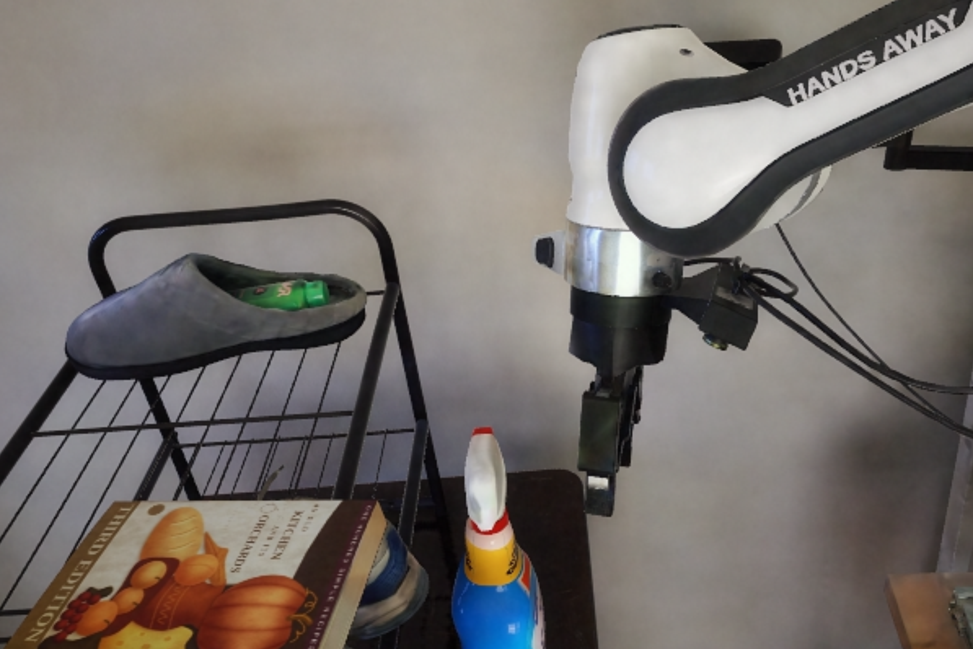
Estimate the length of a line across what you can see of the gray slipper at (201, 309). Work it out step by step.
Real span: about 25.3 cm
Opposite edges: (67, 336), (355, 280)
Apparent span = sqrt((355 - 67)^2 + (336 - 280)^2) = 293 px
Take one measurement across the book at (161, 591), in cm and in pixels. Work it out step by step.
Real span: about 20.3 cm
Opposite edges: (47, 587), (361, 599)
Apparent span = sqrt((361 - 47)^2 + (599 - 587)^2) = 314 px
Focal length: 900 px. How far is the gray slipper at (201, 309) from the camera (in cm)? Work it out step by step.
Distance from the camera = focal length * real span / apparent span = 900 * 25.3 / 293 = 77.7 cm
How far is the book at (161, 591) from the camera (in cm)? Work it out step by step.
Distance from the camera = focal length * real span / apparent span = 900 * 20.3 / 314 = 58.2 cm
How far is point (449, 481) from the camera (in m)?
1.115
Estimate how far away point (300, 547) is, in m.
0.571
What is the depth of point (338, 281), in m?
0.846
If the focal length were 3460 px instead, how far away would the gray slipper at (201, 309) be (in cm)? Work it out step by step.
Distance from the camera = focal length * real span / apparent span = 3460 * 25.3 / 293 = 298.8 cm
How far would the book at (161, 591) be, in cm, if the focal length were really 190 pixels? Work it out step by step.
Distance from the camera = focal length * real span / apparent span = 190 * 20.3 / 314 = 12.3 cm
